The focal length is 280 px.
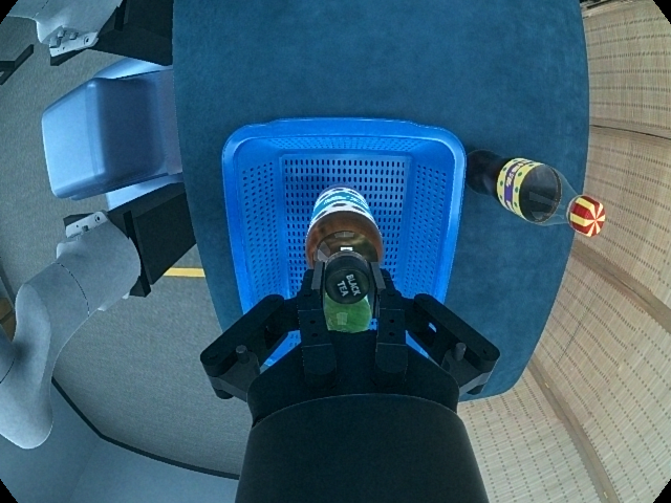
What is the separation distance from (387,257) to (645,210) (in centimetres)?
93.7

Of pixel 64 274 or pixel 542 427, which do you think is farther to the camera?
pixel 542 427

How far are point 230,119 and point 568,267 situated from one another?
1.253 meters

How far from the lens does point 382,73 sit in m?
0.323

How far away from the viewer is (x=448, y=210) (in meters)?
0.298

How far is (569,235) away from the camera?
0.415 metres

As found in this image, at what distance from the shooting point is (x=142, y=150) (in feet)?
1.465

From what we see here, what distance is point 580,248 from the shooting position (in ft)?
2.677

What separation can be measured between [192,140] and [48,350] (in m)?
0.369

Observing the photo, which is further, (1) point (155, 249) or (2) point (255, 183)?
(1) point (155, 249)

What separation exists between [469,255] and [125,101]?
0.692 m

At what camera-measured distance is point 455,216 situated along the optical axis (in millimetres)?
297

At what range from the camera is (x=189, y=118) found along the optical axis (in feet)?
1.134

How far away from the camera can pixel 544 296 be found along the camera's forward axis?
47.3 cm

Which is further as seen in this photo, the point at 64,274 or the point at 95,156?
the point at 95,156

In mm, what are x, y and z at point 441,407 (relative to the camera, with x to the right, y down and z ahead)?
(29, 43, 65)

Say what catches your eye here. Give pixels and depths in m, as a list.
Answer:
- brown tea bottle (344, 203): 0.240 m
- cola bottle (526, 188): 0.217 m
- blue basket (277, 150): 0.359 m

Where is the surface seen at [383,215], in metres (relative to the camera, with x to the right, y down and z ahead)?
(0.070, -0.053, 0.403)
